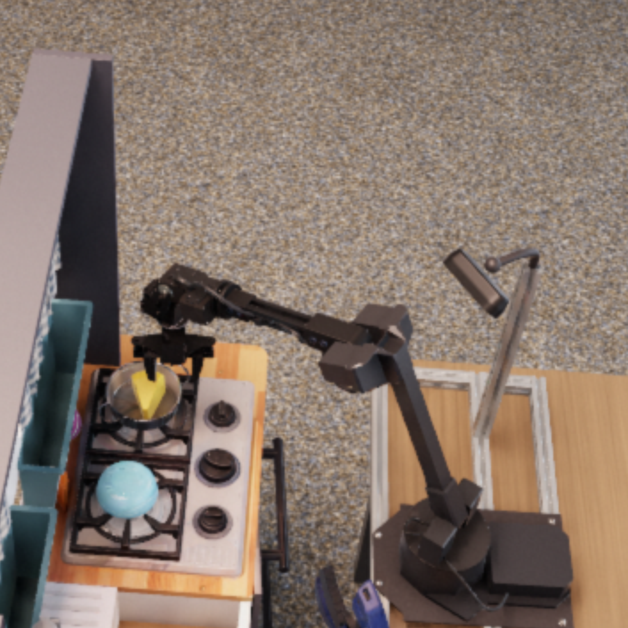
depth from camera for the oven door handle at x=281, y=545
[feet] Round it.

About 6 feet

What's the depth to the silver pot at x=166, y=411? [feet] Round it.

About 6 feet

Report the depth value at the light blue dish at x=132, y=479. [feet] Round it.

About 5 feet

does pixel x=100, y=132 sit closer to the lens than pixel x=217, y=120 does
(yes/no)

Yes

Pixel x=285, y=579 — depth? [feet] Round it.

About 7 feet

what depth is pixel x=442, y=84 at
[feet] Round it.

About 10 feet

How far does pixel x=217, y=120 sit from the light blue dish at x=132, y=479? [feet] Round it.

About 5 feet

